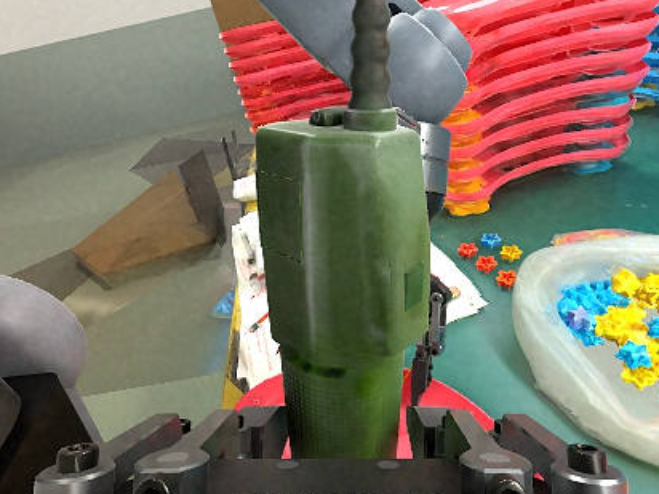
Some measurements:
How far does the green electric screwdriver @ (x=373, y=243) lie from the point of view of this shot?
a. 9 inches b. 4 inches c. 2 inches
b. 4 inches
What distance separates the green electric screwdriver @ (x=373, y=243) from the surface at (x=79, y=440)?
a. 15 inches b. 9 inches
a. 15 inches
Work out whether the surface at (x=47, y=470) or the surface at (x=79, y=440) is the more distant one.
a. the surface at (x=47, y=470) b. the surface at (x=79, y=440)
b. the surface at (x=79, y=440)
